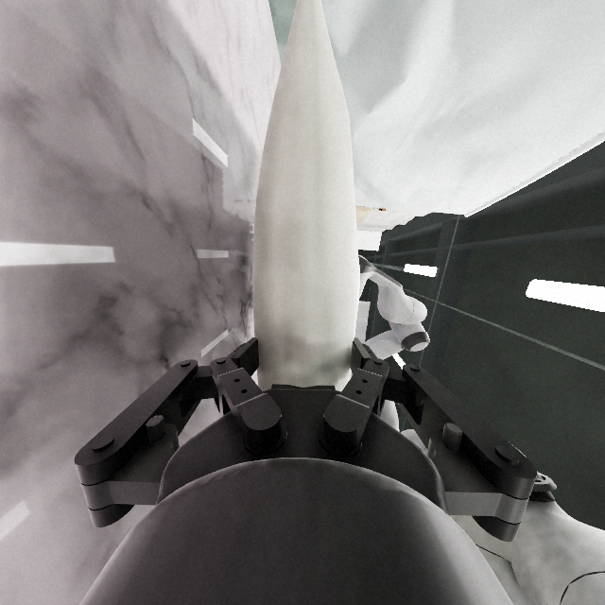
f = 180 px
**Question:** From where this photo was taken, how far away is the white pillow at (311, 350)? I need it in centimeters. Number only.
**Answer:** 11.4

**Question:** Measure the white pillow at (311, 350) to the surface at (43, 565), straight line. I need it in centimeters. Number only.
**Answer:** 15.3

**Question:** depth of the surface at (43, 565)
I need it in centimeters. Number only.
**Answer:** 8.2

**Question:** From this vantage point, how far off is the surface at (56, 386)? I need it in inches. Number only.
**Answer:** 3.2

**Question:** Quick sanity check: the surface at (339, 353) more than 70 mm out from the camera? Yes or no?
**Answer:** yes

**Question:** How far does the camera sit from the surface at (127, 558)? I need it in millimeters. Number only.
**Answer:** 25

